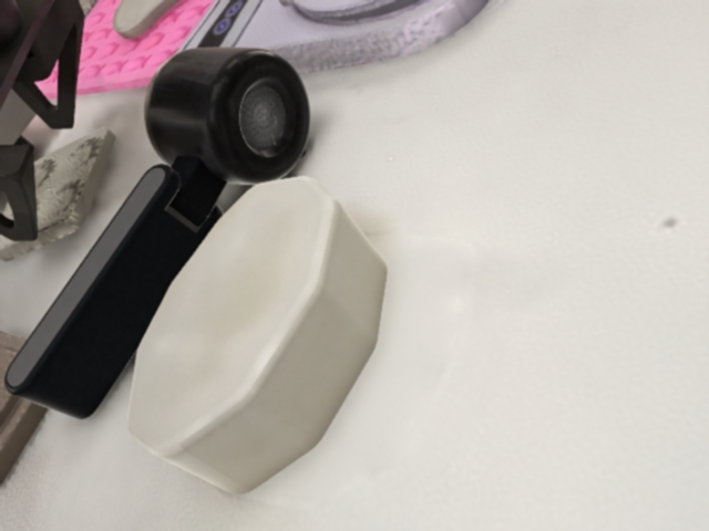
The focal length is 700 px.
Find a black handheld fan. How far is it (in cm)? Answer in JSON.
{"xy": [207, 144], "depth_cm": 28.8}
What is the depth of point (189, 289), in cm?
24.6
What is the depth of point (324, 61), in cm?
35.0
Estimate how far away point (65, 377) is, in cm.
28.0
